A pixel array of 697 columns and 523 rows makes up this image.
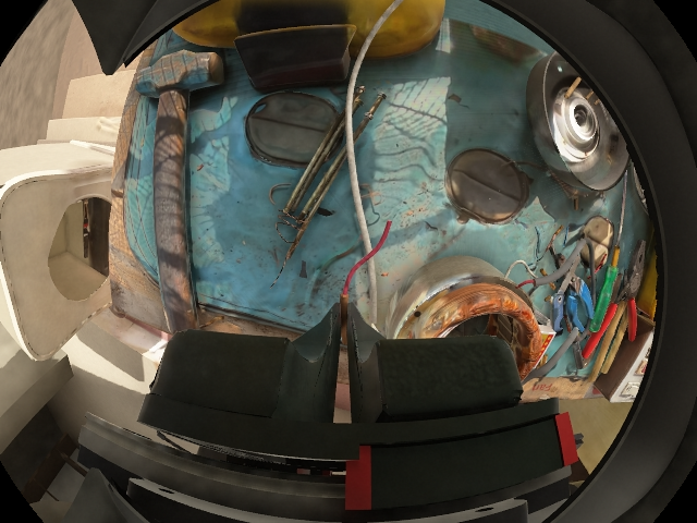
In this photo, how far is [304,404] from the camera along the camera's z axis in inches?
1.82

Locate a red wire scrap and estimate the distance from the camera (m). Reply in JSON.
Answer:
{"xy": [366, 258], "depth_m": 0.139}

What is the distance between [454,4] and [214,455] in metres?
0.492

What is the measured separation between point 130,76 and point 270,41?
1.784 metres

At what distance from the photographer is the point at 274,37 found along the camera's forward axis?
0.128 meters

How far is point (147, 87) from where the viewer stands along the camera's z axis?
0.153 m

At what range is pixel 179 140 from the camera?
0.173 m

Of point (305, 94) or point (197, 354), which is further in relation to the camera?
point (305, 94)

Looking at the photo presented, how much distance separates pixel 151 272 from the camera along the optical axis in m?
0.226

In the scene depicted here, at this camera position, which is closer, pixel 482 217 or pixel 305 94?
pixel 305 94

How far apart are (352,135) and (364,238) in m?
0.076

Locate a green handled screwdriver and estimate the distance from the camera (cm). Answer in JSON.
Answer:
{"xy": [596, 325], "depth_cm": 22.6}

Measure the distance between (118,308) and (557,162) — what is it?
0.467 metres

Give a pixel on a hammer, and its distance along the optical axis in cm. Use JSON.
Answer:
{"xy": [168, 155], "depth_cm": 17.2}

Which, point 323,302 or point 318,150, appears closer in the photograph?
point 318,150

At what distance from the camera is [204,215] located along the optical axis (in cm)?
20.9

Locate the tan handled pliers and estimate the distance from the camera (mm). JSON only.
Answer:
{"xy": [623, 327], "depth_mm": 236}

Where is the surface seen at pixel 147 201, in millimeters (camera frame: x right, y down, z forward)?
(-185, -56, 204)

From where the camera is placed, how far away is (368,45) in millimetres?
149

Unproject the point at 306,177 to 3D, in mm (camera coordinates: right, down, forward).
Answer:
(-30, -61, 192)

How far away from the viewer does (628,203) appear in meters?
0.196
